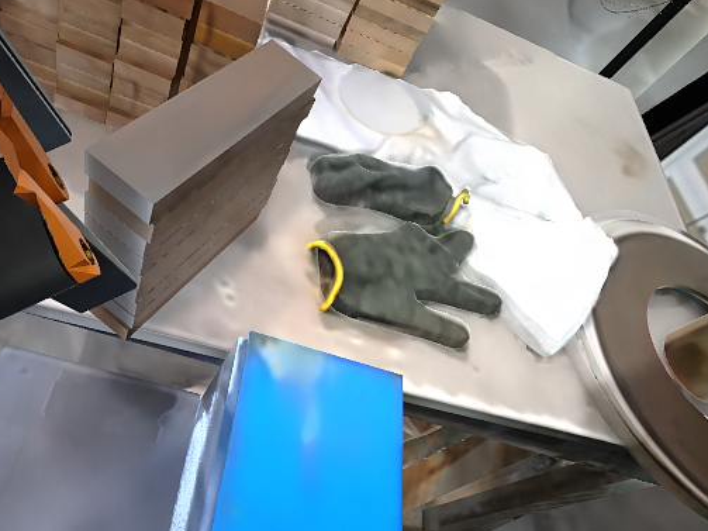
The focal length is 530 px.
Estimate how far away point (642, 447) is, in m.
0.507
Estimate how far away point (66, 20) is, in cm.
41.0
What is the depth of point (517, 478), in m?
1.214
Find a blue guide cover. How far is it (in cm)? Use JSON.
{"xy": [317, 419], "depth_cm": 28.5}
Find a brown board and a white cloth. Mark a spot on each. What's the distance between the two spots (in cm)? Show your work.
Brown board: at (178, 130), depth ~ 29.8 cm
White cloth: at (534, 282), depth ~ 56.7 cm
Offset across the image ~ 33.1 cm
Depth offset = 56.7 - 29.8 = 26.9 cm
Total distance = sqrt(offset across the image**2 + depth offset**2) = sqrt(33.1**2 + 26.9**2) = 42.7 cm
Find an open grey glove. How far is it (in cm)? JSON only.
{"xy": [421, 271], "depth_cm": 51.8}
